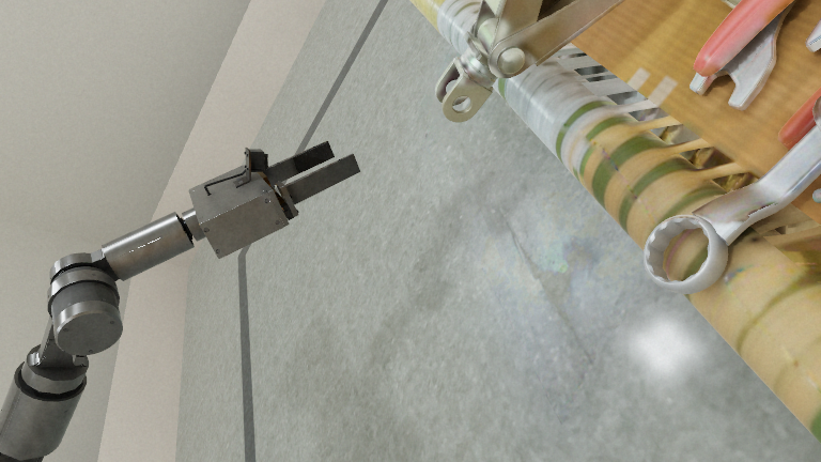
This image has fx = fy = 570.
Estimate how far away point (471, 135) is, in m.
1.303
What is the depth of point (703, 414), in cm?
69.2
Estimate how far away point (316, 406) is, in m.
1.523
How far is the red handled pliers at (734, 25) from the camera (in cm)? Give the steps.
Actual size ≈ 1.6 cm
Endpoints: (726, 17), (750, 41)
Size in pixels = sqrt((750 - 726)^2 + (41 - 17)^2) = 34 px
Depth = focal length * actual size / size in pixels = 570 * 1.6 / 34 = 26.8 cm
